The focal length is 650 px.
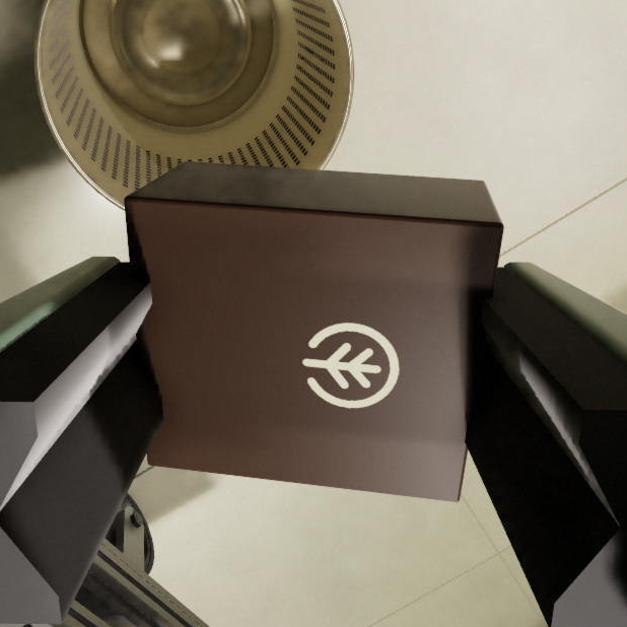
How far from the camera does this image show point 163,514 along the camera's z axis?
1.004 m

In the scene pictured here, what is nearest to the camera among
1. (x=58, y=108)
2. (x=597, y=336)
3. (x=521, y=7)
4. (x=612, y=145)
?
(x=597, y=336)

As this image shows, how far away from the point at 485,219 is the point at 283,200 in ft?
0.083

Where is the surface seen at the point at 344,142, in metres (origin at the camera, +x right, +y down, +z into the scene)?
(0.037, -0.205, 0.780)

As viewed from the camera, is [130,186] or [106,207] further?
[106,207]

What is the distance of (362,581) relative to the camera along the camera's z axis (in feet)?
3.911

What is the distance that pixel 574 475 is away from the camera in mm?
62

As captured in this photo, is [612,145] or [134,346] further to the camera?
[612,145]

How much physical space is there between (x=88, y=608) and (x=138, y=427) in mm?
748

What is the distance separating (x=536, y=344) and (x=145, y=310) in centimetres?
4.8

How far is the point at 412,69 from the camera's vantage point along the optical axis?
0.755 metres

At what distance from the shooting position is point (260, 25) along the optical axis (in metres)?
0.685

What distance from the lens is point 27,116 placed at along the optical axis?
0.689 metres

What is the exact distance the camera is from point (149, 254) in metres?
0.085

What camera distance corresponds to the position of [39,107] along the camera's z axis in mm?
687

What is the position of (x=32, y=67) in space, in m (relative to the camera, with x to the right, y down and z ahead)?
(-0.287, -0.252, 0.668)
